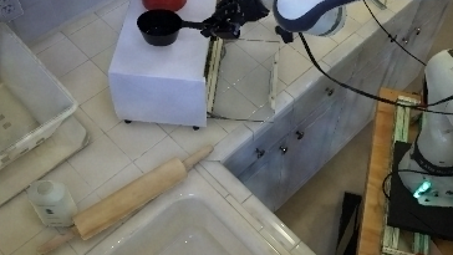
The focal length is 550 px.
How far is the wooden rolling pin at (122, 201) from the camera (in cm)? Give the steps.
True span ≈ 44.1 cm
Edges: (37, 252), (213, 148)
Span in pixels = sqrt((213 - 37)^2 + (252 - 148)^2) = 204 px
Depth = focal length * true span / span in pixels = 550 * 44.1 / 204 = 118.9 cm
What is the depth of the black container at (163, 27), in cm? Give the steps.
True span ≈ 15.4 cm
Edges: (138, 27), (205, 27)
Span in pixels = 205 - 138 = 67 px
Depth = focal length * true span / span in pixels = 550 * 15.4 / 67 = 126.4 cm
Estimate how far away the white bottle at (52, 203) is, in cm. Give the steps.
True span ≈ 9.2 cm
Edges: (31, 203), (74, 203)
Span in pixels = 74 - 31 = 43 px
Depth = focal length * true span / span in pixels = 550 * 9.2 / 43 = 117.7 cm
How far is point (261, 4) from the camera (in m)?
1.156
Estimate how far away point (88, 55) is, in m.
1.532
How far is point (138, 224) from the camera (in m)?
1.246
